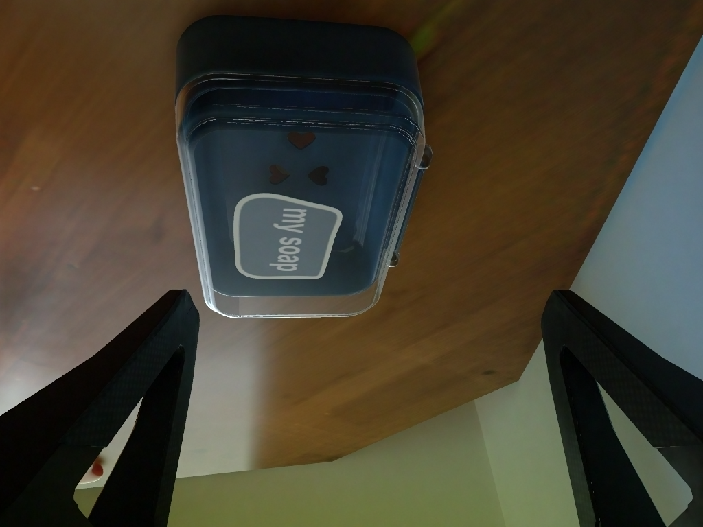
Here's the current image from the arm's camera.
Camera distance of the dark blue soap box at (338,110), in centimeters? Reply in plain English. The dark blue soap box at (338,110) appears at a camera distance of 15.9 cm.
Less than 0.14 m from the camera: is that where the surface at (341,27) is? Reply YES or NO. NO
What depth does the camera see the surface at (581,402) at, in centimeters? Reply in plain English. Along the camera's viewing axis, the surface at (581,402) is 12.4 cm out.
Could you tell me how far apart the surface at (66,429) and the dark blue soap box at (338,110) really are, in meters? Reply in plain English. The distance separating the surface at (66,429) and the dark blue soap box at (338,110) is roughly 0.114 m.
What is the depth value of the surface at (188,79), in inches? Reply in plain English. From the viewpoint of this photo, the surface at (188,79) is 6.4 in away.
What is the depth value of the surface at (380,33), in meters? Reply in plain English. From where the picture was taken, the surface at (380,33) is about 0.181 m away.
